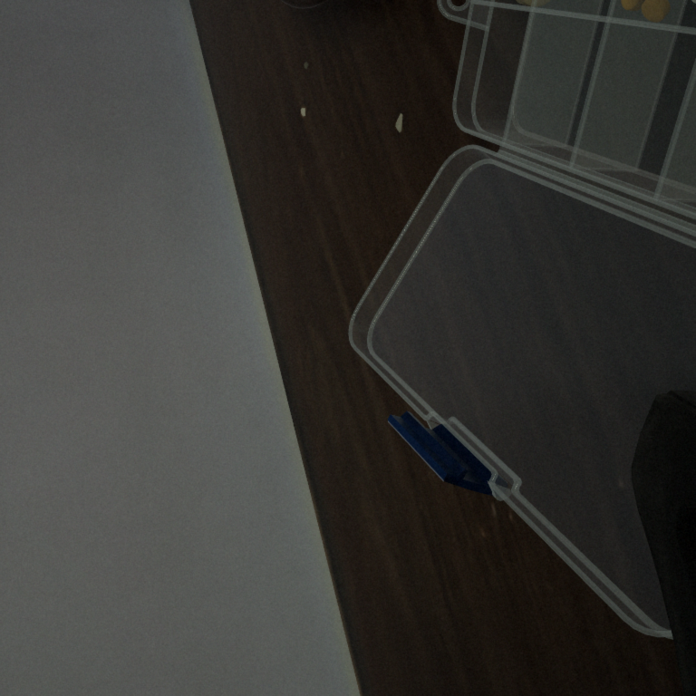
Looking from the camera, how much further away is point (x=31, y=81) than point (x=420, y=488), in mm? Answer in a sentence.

How much farther point (x=31, y=81) is than point (x=420, y=488) from the camera: 187 millimetres.

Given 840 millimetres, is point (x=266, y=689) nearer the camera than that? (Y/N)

Y

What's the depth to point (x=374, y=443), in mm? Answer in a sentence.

In camera coordinates, point (x=374, y=443) has a depth of 309 millimetres.

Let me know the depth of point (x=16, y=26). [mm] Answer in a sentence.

The z-distance from the camera to point (x=16, y=26) is 481 millimetres.

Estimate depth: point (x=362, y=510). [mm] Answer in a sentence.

Point (x=362, y=510) has a depth from the camera of 324 millimetres.

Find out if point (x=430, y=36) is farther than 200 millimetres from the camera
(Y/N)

Y

